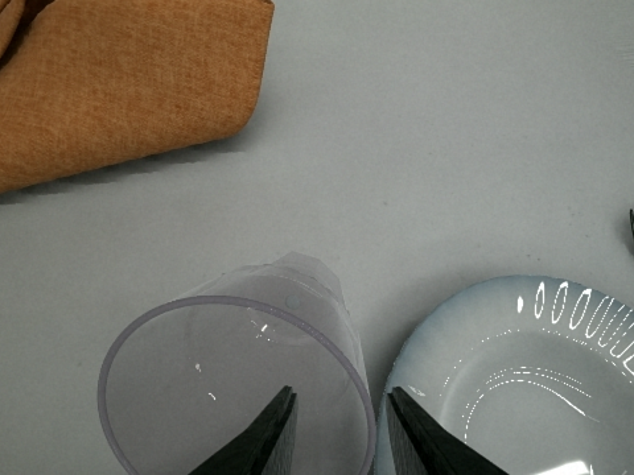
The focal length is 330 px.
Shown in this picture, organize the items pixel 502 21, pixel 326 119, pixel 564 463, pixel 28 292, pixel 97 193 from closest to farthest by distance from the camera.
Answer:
pixel 564 463 < pixel 28 292 < pixel 97 193 < pixel 326 119 < pixel 502 21

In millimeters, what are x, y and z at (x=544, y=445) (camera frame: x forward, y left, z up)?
(170, -124, -112)

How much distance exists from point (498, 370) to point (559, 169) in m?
0.17

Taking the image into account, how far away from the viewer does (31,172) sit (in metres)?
0.20

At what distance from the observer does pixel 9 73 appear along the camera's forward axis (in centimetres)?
20.5

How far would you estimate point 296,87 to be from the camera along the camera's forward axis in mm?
262

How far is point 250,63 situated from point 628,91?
333 millimetres

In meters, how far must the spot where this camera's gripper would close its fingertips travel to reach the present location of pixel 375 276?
0.10

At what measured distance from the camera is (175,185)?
0.738 ft

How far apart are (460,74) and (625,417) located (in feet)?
0.87

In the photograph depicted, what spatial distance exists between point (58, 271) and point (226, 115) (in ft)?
0.45

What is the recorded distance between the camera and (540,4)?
1.047 ft

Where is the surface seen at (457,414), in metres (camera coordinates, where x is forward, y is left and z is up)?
(0.171, -0.076, -0.095)

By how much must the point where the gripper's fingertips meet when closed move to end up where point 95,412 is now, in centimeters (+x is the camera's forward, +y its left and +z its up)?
(5.6, 12.2, -3.8)

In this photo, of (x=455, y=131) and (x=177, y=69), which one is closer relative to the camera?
(x=177, y=69)

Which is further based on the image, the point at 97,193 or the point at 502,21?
the point at 502,21

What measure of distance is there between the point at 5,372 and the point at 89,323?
0.04 meters

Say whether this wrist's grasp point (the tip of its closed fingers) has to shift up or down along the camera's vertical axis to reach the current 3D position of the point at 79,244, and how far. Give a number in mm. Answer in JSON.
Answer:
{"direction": "up", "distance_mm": 48}

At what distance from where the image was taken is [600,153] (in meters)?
0.25

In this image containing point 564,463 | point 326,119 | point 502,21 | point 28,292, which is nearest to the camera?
point 564,463

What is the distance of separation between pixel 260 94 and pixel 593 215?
26.7 cm

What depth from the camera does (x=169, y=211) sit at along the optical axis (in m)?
0.22

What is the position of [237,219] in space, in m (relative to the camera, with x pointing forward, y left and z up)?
(0.217, 0.051, 0.012)

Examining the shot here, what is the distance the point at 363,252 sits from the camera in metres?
0.21

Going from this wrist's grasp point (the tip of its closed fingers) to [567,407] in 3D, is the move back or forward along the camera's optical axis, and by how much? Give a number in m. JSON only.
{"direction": "forward", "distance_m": 0.058}

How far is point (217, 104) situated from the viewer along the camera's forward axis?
20.3cm

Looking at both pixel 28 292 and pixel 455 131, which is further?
pixel 455 131
